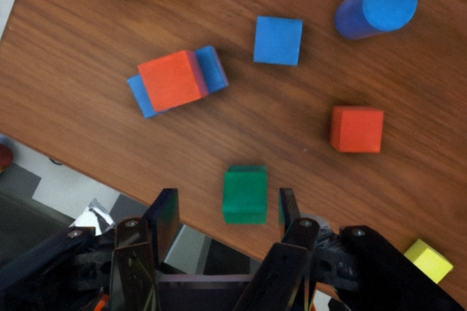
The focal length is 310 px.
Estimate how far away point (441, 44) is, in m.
0.230
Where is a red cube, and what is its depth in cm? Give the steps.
Pixel: (161, 85)
Edge pixels: (165, 56), (181, 104)
Span in pixels = √((181 - 165)² + (104 - 56)²) = 51 px
Actual span ≈ 2.8 cm
Depth = focal length × actual span / span in pixels = 310 × 2.8 / 51 = 17.0 cm
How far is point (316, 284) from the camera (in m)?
0.121
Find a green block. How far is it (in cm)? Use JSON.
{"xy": [245, 195], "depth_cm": 20.9}
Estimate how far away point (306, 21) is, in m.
0.227
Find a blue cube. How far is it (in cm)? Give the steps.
Pixel: (279, 48)
Edge pixels: (275, 64), (280, 18)
Span in pixels = √((280 - 275)² + (64 - 18)²) = 46 px
Actual span ≈ 2.9 cm
Depth = focal length × actual span / span in pixels = 310 × 2.9 / 46 = 19.5 cm
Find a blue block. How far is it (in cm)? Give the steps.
Pixel: (214, 79)
Edge pixels: (202, 47), (219, 89)
Span in pixels = √((219 - 202)² + (89 - 47)²) = 45 px
Actual span ≈ 2.9 cm
Depth = focal length × actual span / span in pixels = 310 × 2.9 / 45 = 20.0 cm
